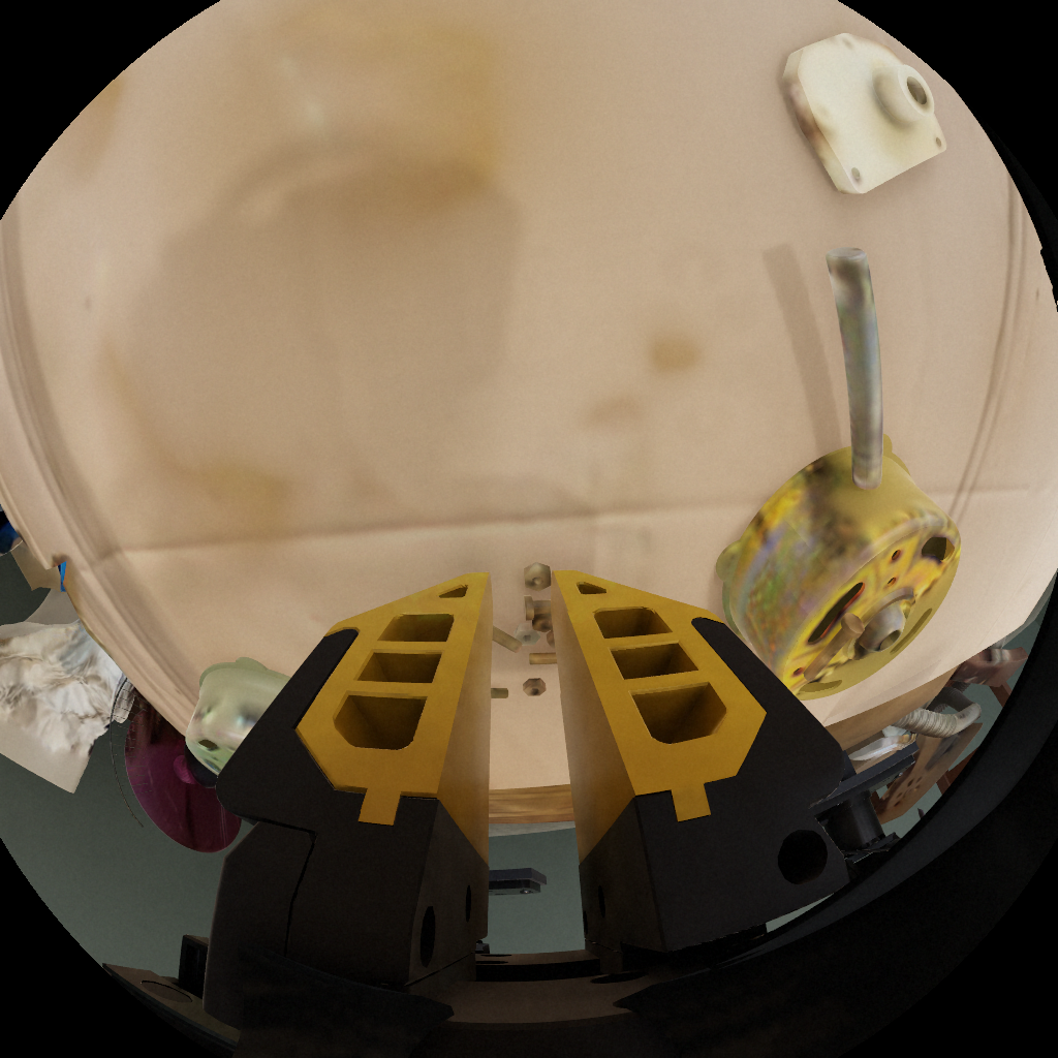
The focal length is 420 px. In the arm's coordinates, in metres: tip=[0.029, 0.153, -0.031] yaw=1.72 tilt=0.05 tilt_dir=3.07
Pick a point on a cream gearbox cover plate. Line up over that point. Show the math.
Cream gearbox cover plate: at (844, 170)
Where the gripper would land: (517, 551)
Offset right in the image: about 0.071 m
Offset up in the image: about 0.101 m
Image right, in the arm's axes = (cos(yaw), sin(yaw)) = (cos(1.72), sin(1.72)) = (-0.149, 0.989)
Image up, in the arm's axes = (-sin(yaw), cos(yaw)) = (-0.989, -0.149)
Move = offset right * image right + offset up * image up = 0.071 * (-0.149, 0.989) + 0.101 * (-0.989, -0.149) = (-0.110, 0.055) m
Target = tip + move = (0.029, 0.153) + (-0.110, 0.055) = (-0.081, 0.208) m
Distance to move = sqrt((-0.110)^2 + 0.055^2) = 0.123 m
Lined up to begin with (within 0.02 m)? 0.123 >= 0.02, so no
